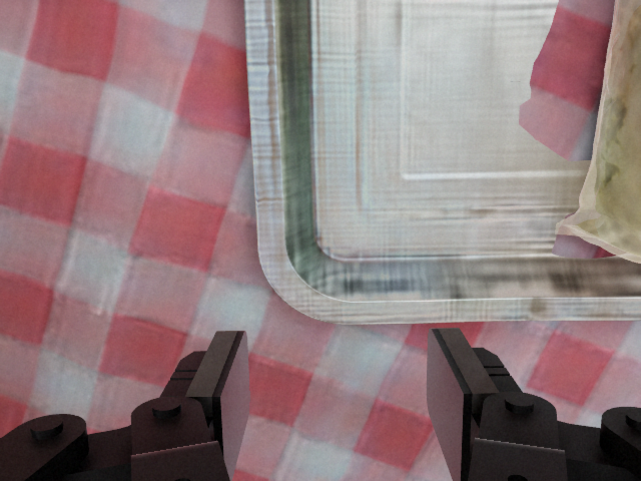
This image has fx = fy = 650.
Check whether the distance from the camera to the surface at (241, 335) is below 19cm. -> yep
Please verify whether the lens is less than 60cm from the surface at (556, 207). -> yep
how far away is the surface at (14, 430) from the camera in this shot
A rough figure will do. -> Looks like 11cm.
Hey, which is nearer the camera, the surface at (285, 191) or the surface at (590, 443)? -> The surface at (590, 443).
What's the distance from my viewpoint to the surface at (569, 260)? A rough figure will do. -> It's 27cm away.
